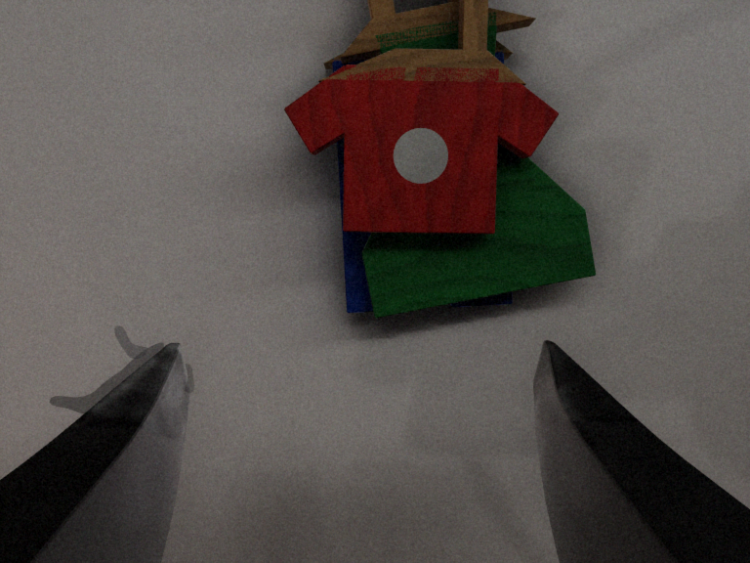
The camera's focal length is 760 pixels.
Please report the left/right offset of the red toy located at column 400, row 124 from the gripper. (Unit: mm)
Answer:
Right: 7 millimetres
how much further does the gripper need to advance to be level with the red toy located at column 400, row 124
(Unit: mm)
Answer:
43 millimetres
Tell me the distance from the viewpoint to the surface at column 702, row 404. (Unit: mm)
Answer:
165 millimetres
What forward advance puts the fingertips level with the surface at column 263, row 4 in mm?
Answer:
75 millimetres
